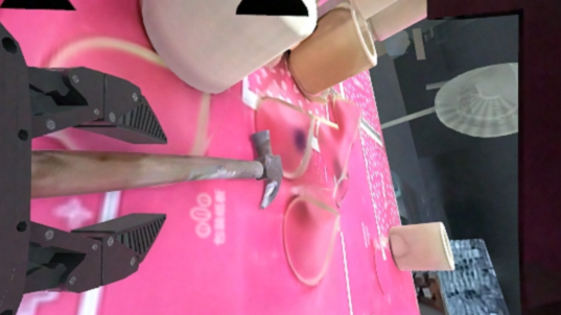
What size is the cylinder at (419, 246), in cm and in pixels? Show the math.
Actual size: about 17.3 cm
Opposite edges: (389, 246), (450, 246)
Apparent size = 450 - 389 = 61 px
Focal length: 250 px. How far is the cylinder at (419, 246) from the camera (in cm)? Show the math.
Distance from the camera = focal length * actual size / apparent size = 250 * 17.3 / 61 = 70.9 cm
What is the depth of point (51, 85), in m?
0.096
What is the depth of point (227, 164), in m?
0.272
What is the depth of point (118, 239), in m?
0.137
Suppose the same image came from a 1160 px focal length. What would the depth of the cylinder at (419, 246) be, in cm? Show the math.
Distance from the camera = focal length * actual size / apparent size = 1160 * 17.3 / 61 = 329.0 cm
